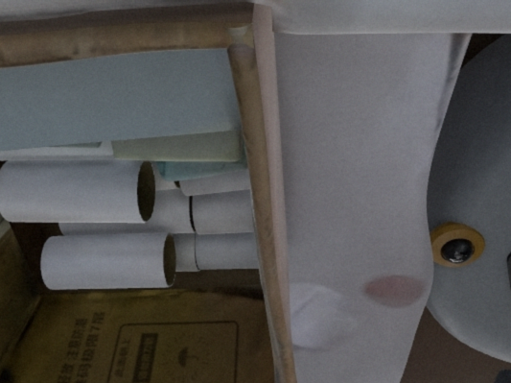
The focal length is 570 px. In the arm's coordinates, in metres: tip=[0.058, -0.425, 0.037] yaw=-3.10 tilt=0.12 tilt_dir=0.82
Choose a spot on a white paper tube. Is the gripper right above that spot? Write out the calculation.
White paper tube: pixel (97, 255)
Where the gripper would land: (249, 44)
Error right in the picture ≈ -0.125 m
Error up in the picture ≈ -0.235 m
Picture right, in the arm's axes = (cos(yaw), sin(yaw)) = (cos(-3.10), sin(-3.10)) = (-0.999, -0.042)
Picture up, in the arm's axes = (-sin(yaw), cos(yaw)) = (0.042, -0.999)
Move = error right × picture right + error up × picture up = -0.125 × (-0.999, -0.042) + (-0.235) × (0.042, -0.999) = (0.115, 0.240) m
Goal = tip + move = (0.058, -0.425) + (0.115, 0.240) = (0.173, -0.185) m
Length of the move = √(0.115² + 0.240²) = 0.266 m
Lined up (within 0.02 m)? 0.266 ≥ 0.02, so no
